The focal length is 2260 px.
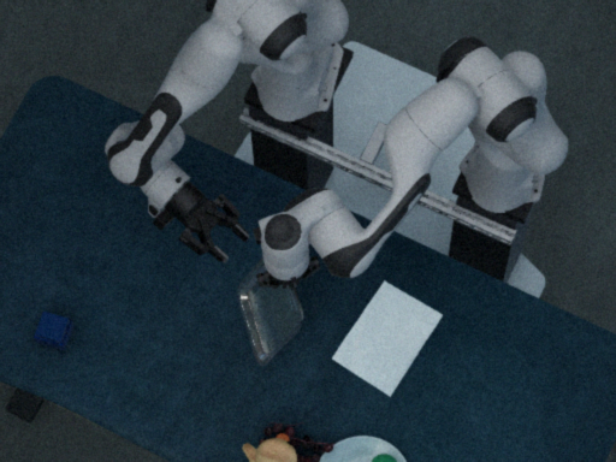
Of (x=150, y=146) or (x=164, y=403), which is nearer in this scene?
(x=150, y=146)

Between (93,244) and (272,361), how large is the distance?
0.468 metres

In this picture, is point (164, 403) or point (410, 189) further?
point (164, 403)

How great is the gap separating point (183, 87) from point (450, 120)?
542mm

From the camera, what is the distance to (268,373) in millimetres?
4762

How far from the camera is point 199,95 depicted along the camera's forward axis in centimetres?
434.0

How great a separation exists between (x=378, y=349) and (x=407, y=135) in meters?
0.755

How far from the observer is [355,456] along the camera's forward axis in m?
4.696

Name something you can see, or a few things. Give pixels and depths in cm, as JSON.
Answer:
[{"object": "blue toy brick", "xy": [58, 335], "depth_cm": 473.6}, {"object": "white rectangular sheet", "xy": [395, 348], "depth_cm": 477.5}]

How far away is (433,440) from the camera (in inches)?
185.47

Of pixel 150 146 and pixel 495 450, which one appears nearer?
pixel 150 146

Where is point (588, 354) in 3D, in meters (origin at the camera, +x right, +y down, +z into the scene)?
(0.594, 0.261, 4.768)

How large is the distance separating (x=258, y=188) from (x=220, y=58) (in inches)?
26.64

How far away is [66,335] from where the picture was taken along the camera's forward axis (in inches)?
187.25

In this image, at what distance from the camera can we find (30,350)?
4.785 m

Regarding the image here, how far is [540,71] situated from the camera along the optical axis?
4284 mm

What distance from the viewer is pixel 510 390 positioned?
4744mm

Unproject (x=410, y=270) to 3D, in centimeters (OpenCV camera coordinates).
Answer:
(22.0, 8.4, 483.3)
